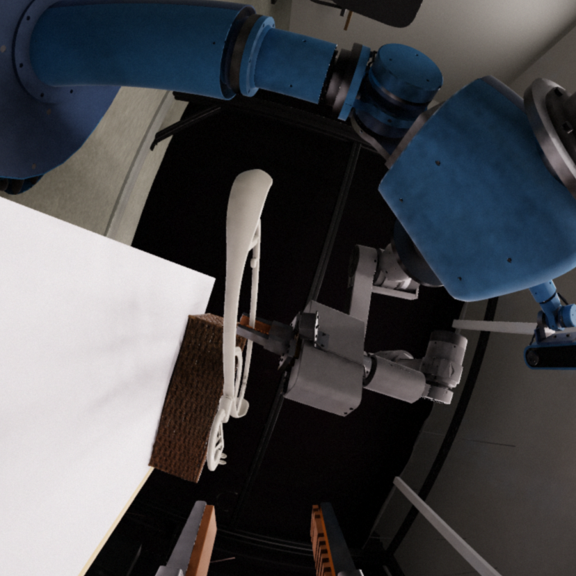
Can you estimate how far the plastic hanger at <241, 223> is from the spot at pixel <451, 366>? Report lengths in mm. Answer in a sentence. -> The distance of the spot at pixel <451, 366> from the plastic hanger at <241, 223> is about 352 millimetres.
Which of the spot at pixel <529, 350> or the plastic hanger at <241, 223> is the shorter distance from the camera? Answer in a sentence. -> In this photo, of the spot at pixel <529, 350> and the plastic hanger at <241, 223>, the one closer to the camera is the plastic hanger at <241, 223>.
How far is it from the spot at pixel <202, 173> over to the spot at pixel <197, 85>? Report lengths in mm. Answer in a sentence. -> Measured point to point, the spot at pixel <202, 173> and the spot at pixel <197, 85> are 1308 millimetres apart.
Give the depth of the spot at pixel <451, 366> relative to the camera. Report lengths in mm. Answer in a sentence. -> From the lens, the spot at pixel <451, 366> is about 408 millimetres away.
